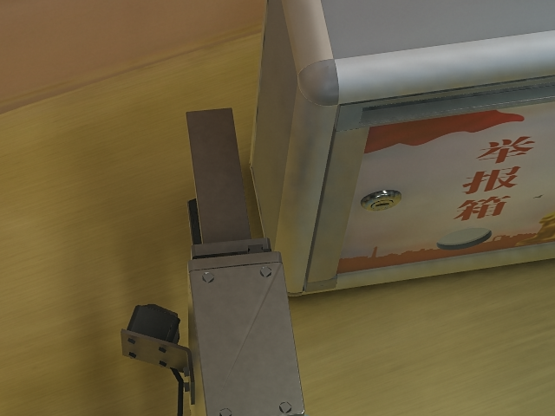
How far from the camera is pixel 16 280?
3.526 feet

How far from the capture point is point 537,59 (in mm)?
831

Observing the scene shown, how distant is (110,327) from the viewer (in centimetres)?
106.7

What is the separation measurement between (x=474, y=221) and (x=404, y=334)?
100 millimetres

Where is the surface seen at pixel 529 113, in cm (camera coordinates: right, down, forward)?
(12.2, -4.5, 88.4)

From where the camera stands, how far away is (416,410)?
105.8cm

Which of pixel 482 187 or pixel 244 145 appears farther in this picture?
pixel 244 145

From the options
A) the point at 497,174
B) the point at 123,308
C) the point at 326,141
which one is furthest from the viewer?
the point at 123,308

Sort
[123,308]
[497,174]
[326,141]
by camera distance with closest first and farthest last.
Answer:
[326,141] < [497,174] < [123,308]

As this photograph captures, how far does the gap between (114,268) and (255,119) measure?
5.14 inches

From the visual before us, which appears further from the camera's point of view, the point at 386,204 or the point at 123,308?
the point at 123,308

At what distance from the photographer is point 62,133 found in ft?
3.65

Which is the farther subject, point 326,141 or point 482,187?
point 482,187

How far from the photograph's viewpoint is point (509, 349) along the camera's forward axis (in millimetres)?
1075

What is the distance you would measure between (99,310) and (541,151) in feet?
0.95

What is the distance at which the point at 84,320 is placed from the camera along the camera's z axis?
42.03 inches

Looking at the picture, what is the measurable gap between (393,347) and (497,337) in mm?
62

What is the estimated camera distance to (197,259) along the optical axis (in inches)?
33.17

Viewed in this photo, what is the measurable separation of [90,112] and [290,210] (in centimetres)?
21.4

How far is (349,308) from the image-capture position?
42.50 inches

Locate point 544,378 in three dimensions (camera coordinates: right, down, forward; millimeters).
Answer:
(156, 100, 1069)

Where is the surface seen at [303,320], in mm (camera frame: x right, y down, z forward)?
(16, 66, 1075)

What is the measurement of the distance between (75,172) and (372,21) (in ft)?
1.07
